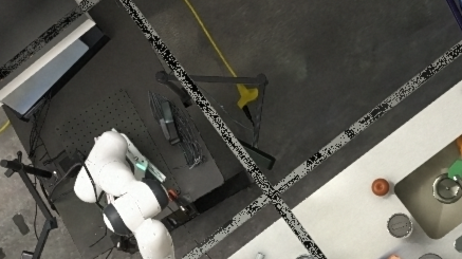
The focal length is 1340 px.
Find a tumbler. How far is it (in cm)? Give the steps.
Pixel: (401, 223)
Endpoints: (390, 216), (409, 235)
Size in the image = √((409 − 390)² + (235 − 216)²) = 27 px
Physical size ≈ 9.0 cm
Distance from the camera = focal length × physical size / size in the image = 1340 × 9.0 / 27 = 446.7 cm
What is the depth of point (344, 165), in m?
5.71
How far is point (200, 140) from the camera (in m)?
4.89
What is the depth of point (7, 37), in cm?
311.0
